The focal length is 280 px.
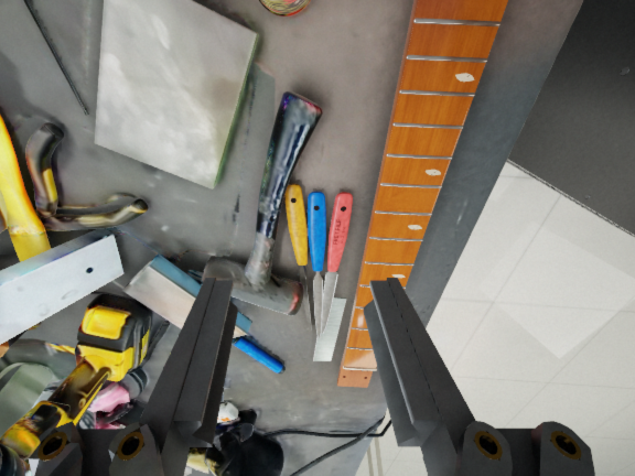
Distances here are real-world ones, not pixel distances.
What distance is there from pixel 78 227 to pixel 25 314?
82 millimetres

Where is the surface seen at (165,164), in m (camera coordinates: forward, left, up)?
(0.219, 0.127, 0.061)

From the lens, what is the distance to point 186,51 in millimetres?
180

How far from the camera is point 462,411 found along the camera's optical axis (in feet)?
0.278

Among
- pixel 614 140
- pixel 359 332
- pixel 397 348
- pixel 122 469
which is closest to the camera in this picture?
pixel 122 469

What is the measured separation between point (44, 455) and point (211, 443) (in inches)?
1.69

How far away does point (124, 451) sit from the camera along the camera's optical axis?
0.213ft

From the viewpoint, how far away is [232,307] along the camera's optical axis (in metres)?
0.127

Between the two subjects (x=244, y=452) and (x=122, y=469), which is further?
(x=244, y=452)

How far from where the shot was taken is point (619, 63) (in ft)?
1.680

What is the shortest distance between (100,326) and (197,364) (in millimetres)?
284

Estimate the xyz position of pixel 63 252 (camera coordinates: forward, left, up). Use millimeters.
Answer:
(222, 223, -13)

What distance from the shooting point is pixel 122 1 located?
0.163 m

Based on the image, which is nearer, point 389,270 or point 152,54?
point 152,54

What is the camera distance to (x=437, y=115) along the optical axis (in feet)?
0.662

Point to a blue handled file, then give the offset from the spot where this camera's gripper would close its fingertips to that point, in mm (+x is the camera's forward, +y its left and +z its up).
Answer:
(316, 222), offset (128, -6, 39)

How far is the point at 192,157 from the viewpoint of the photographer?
0.217 metres

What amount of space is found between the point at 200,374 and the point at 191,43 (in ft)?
0.660
